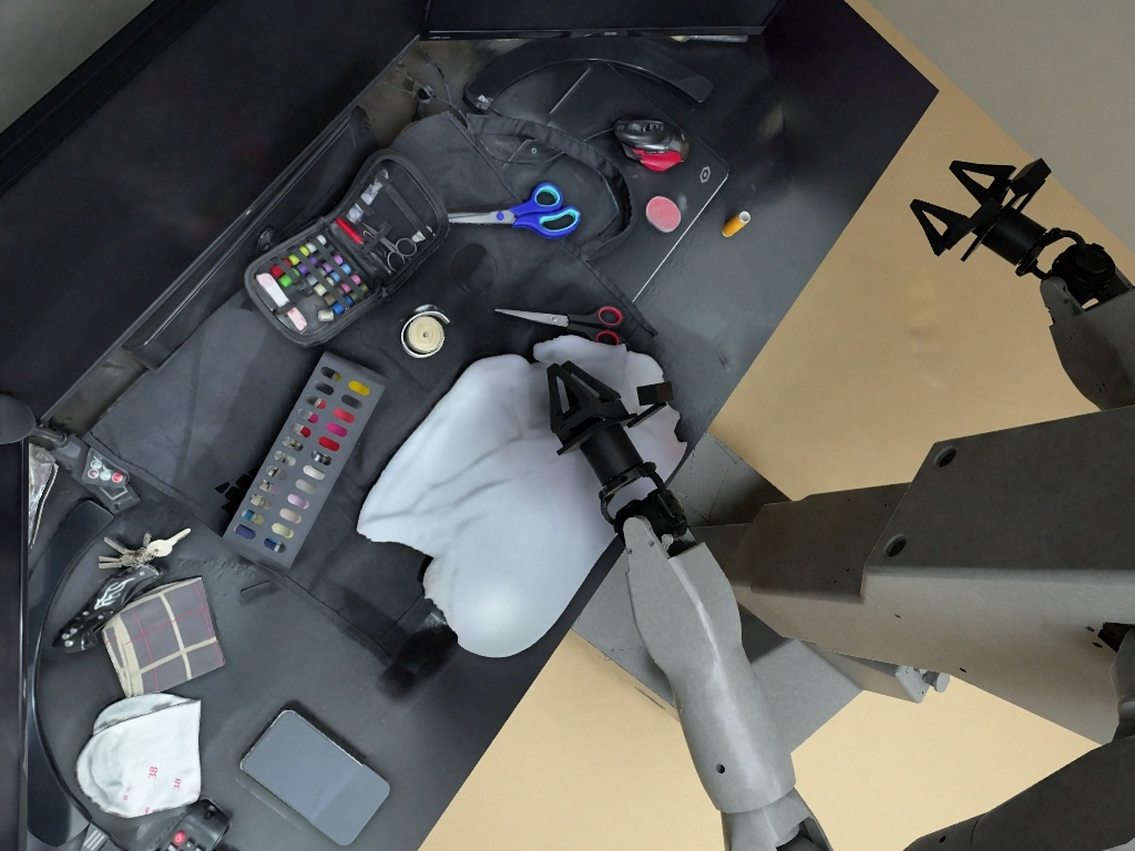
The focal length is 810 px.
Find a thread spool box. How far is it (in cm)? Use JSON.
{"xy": [254, 547], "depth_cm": 89.6}
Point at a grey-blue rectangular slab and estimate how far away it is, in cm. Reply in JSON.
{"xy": [284, 768], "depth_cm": 93.4}
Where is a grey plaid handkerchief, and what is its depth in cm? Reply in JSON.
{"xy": [174, 644], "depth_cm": 92.4}
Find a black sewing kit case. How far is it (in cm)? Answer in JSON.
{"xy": [409, 207], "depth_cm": 98.0}
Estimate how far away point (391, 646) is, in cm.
99.9
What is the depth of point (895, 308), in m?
2.19
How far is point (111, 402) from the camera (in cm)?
95.4
